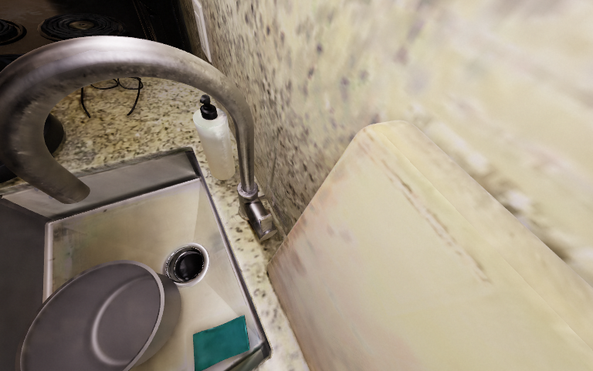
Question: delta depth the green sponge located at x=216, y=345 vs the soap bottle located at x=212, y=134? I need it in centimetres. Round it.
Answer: 6

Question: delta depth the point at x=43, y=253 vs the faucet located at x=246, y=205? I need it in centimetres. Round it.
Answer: 8

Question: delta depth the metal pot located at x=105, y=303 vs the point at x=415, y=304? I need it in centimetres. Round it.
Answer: 32

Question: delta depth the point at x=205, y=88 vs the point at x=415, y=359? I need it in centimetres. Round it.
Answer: 5

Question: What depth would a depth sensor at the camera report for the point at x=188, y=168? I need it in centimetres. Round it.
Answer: 59

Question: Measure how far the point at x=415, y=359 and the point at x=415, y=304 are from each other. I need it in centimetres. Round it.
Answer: 4

